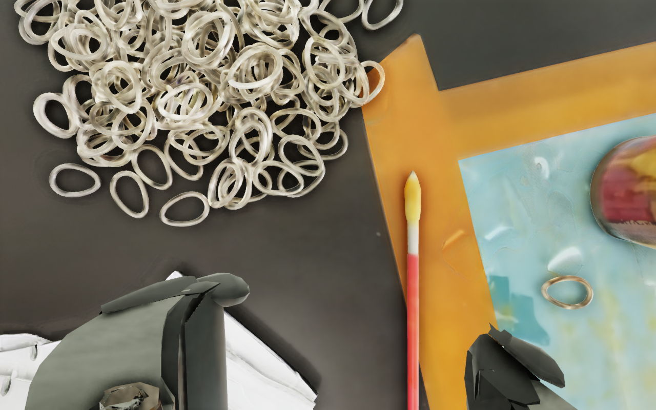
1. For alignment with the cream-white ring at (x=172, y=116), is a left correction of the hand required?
Yes
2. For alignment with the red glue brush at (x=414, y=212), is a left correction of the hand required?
No
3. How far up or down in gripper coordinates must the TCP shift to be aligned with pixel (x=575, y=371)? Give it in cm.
Move the gripper 6.9cm down.
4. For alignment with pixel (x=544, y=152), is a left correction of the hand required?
No
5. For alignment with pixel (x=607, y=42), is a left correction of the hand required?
No
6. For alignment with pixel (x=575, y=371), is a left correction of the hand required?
No
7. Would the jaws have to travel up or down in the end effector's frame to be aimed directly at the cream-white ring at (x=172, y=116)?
The gripper should go up.
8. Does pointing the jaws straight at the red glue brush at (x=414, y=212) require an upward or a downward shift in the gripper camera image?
Up, in its own frame.
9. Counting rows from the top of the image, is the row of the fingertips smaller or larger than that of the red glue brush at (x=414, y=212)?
The row number is larger for the fingertips.
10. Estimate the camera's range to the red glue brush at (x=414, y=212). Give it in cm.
20.3cm, roughly.
